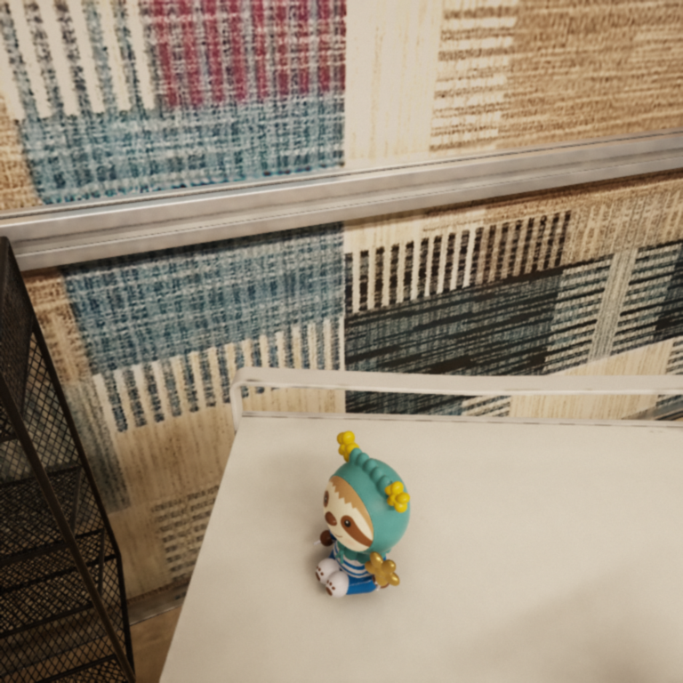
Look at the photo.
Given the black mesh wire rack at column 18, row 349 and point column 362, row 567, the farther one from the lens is the black mesh wire rack at column 18, row 349.
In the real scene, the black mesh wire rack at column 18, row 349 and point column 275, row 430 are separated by fifteen centimetres, point to point.
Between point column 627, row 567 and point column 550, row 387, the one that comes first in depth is point column 627, row 567.
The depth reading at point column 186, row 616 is eighteen centimetres.
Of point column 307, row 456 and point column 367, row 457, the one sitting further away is point column 307, row 456.
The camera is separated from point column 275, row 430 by twenty-five centimetres.
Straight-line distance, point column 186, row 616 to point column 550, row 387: sixteen centimetres.
